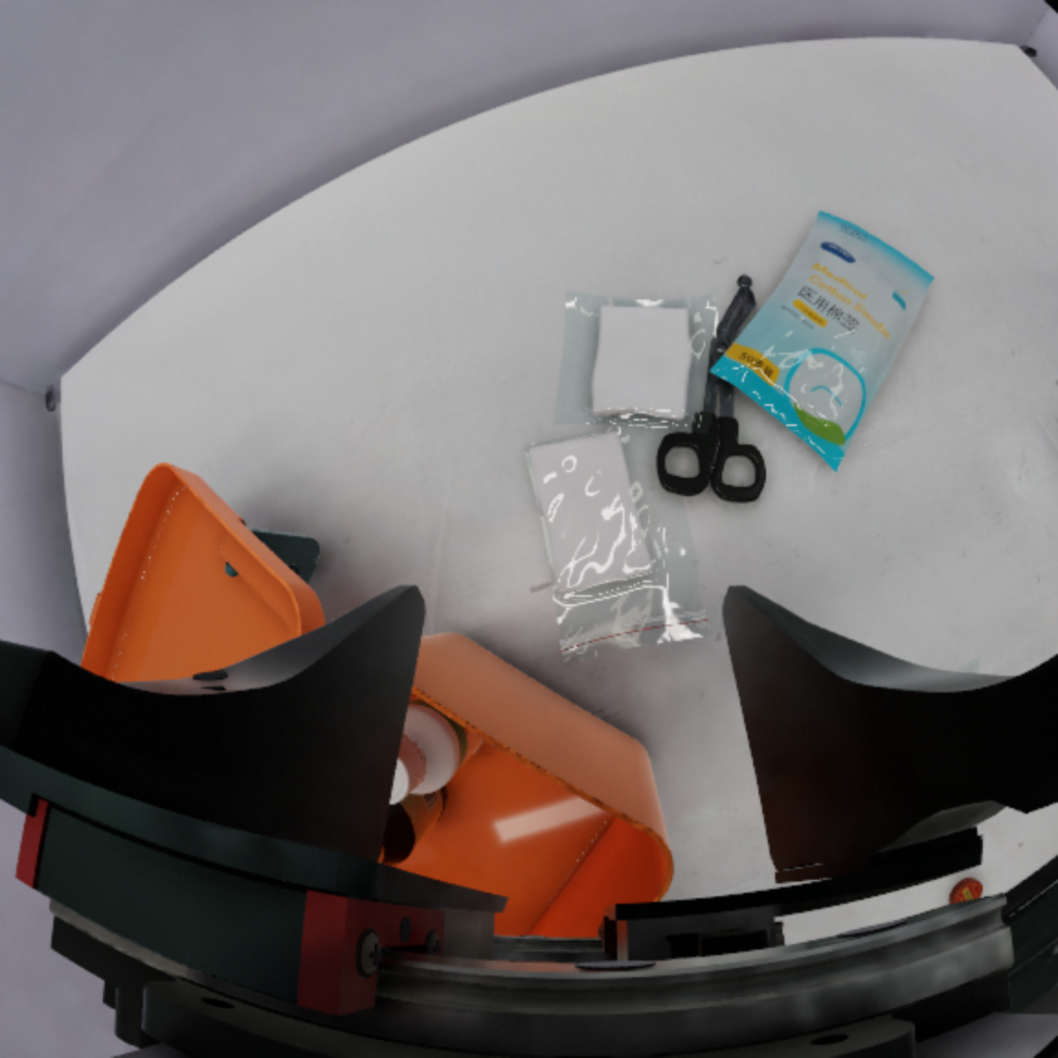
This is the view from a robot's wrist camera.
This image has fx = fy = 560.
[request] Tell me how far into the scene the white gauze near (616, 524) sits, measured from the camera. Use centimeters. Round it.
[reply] 31 centimeters.
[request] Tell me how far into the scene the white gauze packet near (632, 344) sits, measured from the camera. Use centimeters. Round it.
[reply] 31 centimeters.
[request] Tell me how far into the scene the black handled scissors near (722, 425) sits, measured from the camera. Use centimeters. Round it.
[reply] 30 centimeters.
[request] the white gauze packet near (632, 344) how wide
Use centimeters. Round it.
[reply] 9 centimeters.
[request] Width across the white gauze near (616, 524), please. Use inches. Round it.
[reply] 3 inches.
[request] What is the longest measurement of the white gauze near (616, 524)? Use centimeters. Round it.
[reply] 12 centimeters.
